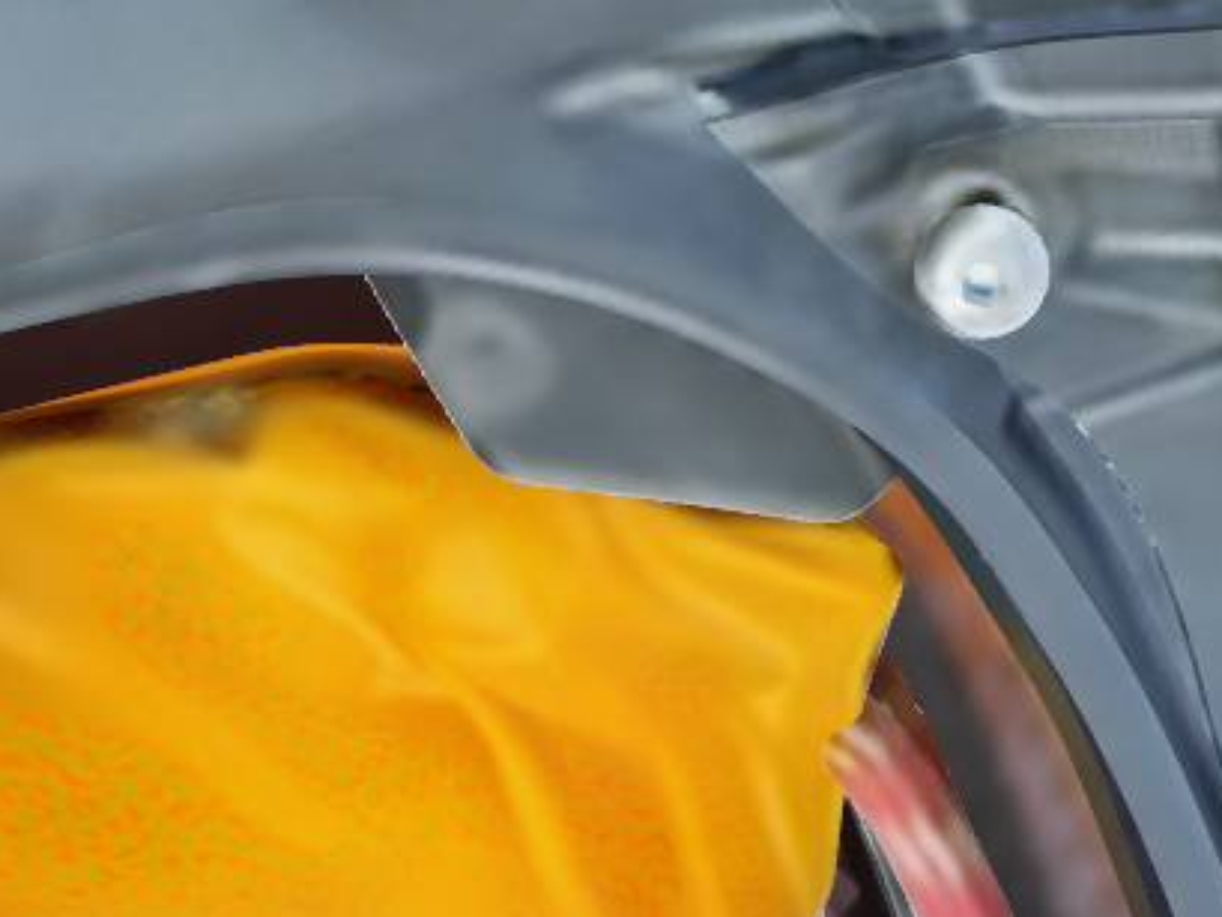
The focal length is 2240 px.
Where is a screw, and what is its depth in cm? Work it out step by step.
Pixel: (990, 297)
Endpoints: (914, 270), (1048, 270)
Size in the image = 1048 - 914 = 134 px
Physical size ≈ 1.1 cm
Distance from the camera = focal length × physical size / size in the image = 2240 × 1.1 / 134 = 18.4 cm
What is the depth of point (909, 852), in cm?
26.8
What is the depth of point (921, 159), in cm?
18.6
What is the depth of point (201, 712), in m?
0.256
